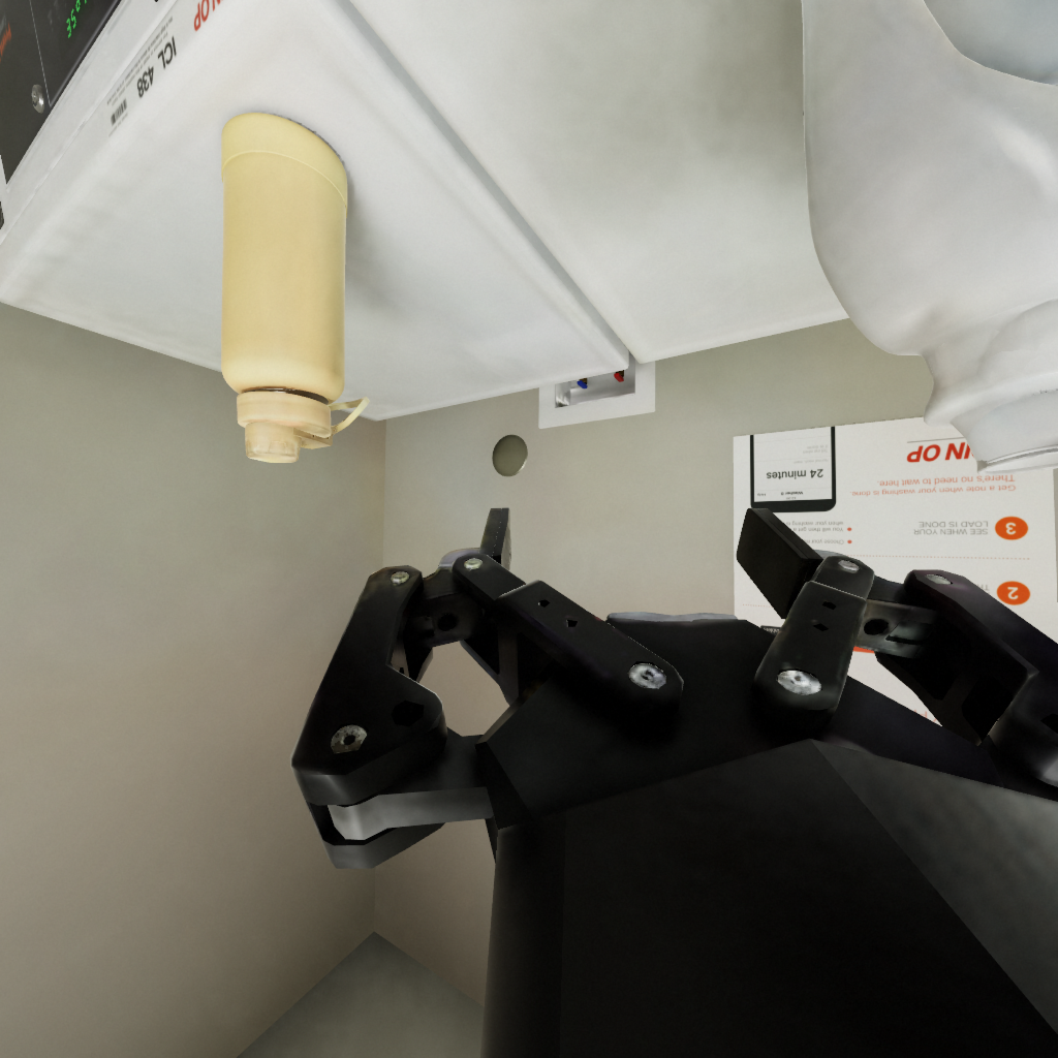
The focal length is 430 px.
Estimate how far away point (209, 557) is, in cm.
90.2
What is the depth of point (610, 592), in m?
0.922
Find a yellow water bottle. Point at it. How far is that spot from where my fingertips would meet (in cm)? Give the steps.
Where the fingertips would meet: pixel (621, 517), depth ≈ 17.1 cm
Yellow water bottle: pixel (287, 170), depth ≈ 32.9 cm
Ahead = object depth - fingertip depth = 32.9 - 17.1 = 15.8 cm
Right of the fingertips ≈ -22.2 cm
Down from the fingertips ≈ -27.1 cm
Total distance = sqrt(ahead^2 + right^2 + down^2) = sqrt(15.8^2 + (-22.2)^2 + (-27.1)^2) = 38.4 cm
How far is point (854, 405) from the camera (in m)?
0.718
